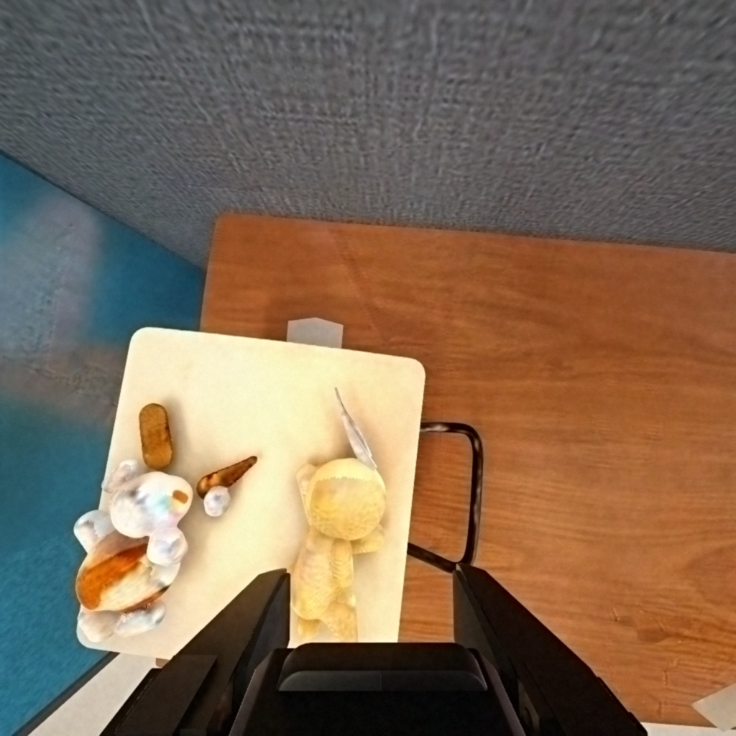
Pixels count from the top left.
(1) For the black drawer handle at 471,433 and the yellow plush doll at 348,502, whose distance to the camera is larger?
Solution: The black drawer handle.
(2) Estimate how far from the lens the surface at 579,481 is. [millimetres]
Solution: 228 mm.
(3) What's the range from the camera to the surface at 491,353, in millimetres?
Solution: 236 mm.
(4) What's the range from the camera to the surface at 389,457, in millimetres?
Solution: 131 mm.
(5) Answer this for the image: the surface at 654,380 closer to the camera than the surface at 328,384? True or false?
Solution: False.
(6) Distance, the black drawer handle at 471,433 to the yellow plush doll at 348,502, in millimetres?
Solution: 119 mm.
